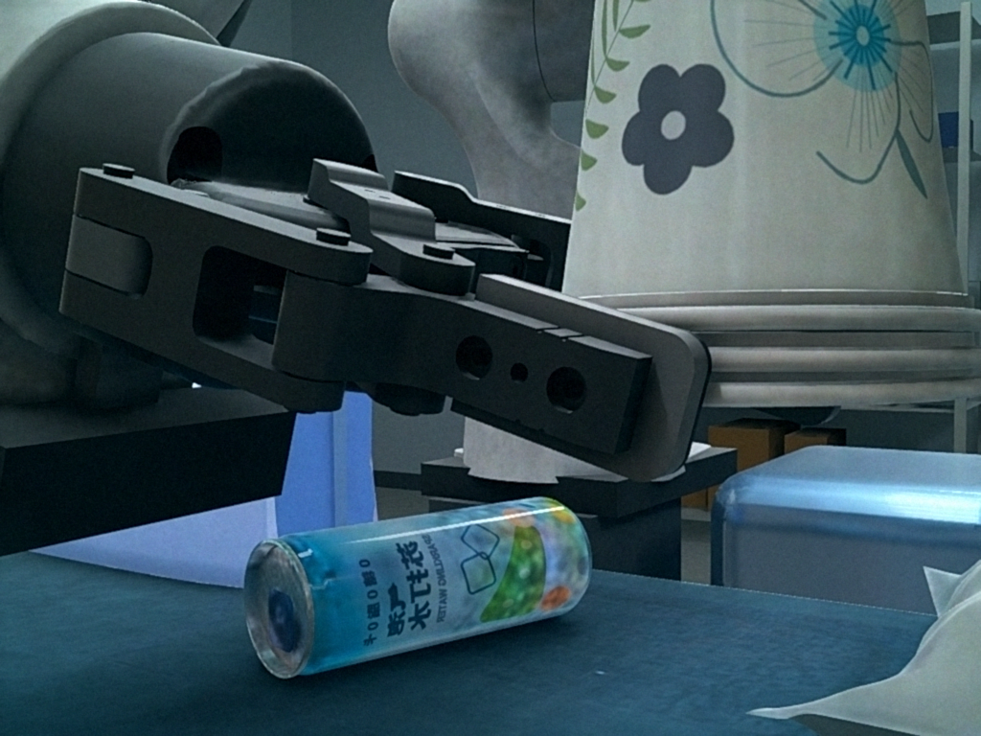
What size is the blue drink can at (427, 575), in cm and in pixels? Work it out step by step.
Actual size ≈ 15.1 cm
Opposite edges: (245, 616), (588, 540)
Apparent size = √((588 - 245)² + (616 - 540)²) = 351 px
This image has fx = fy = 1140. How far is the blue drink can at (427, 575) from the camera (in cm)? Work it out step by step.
Depth = focal length × actual size / apparent size = 1140 × 15.1 / 351 = 49.0 cm
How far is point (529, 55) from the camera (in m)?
0.814
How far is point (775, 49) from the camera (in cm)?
16.8
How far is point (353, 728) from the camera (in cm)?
39.2
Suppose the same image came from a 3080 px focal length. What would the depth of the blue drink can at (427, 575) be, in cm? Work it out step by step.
Depth = focal length × actual size / apparent size = 3080 × 15.1 / 351 = 132.5 cm
